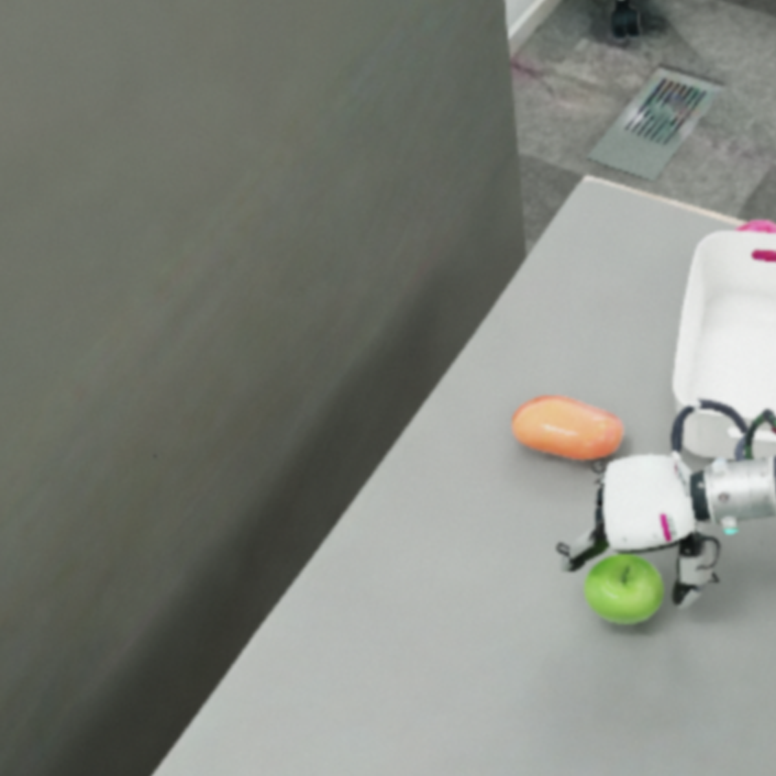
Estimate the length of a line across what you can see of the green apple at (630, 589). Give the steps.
Actual span: about 8.0 cm
Edge pixels: (584, 589), (663, 589)
Span in pixels = 663 - 584 = 79 px
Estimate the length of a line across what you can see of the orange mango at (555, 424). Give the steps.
Actual span: about 12.3 cm
Edge pixels: (515, 411), (619, 445)
Span in pixels = sqrt((619 - 515)^2 + (445 - 411)^2) = 109 px
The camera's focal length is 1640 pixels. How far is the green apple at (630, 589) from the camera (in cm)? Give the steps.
Distance = focal length * actual span / span in pixels = 1640 * 8.0 / 79 = 166.1 cm
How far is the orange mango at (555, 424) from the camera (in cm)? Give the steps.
Distance = focal length * actual span / span in pixels = 1640 * 12.3 / 109 = 185.1 cm
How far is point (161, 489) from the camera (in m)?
1.84
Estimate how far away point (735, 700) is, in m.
1.65
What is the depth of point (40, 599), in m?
1.70
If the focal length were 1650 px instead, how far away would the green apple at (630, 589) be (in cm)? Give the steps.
Distance = focal length * actual span / span in pixels = 1650 * 8.0 / 79 = 167.1 cm
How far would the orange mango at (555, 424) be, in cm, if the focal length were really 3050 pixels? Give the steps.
Distance = focal length * actual span / span in pixels = 3050 * 12.3 / 109 = 344.2 cm
